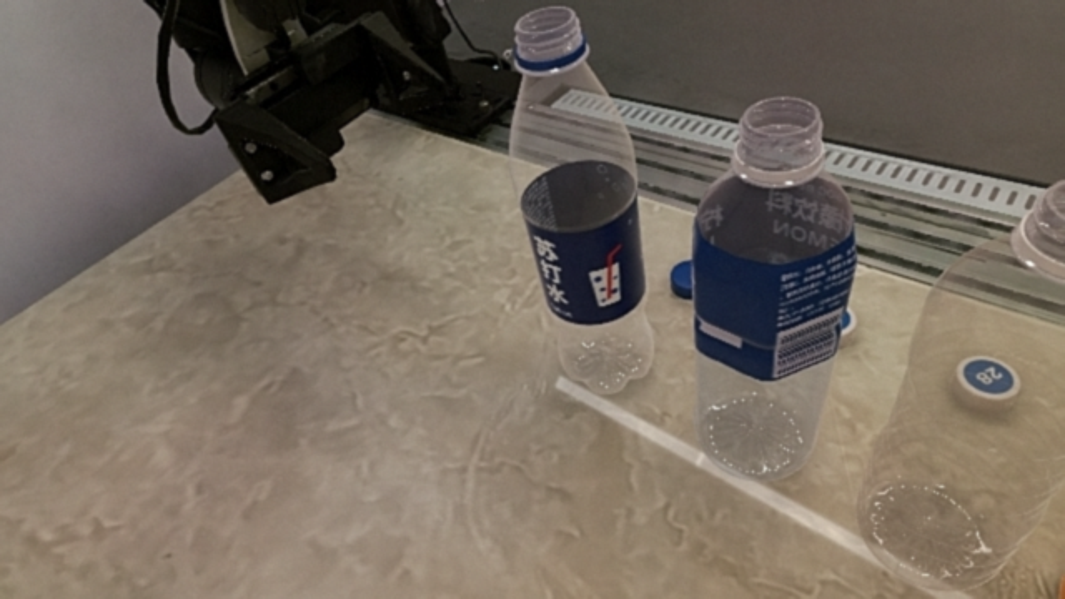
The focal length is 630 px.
Question: For the clear bottle seen at <604, 320>, is its width over 14 centimeters?
Answer: no

Question: Find the distance between the clear bottle seen at <604, 320> and the camera. In cm, please. Leave out the unit.
Answer: 34.3

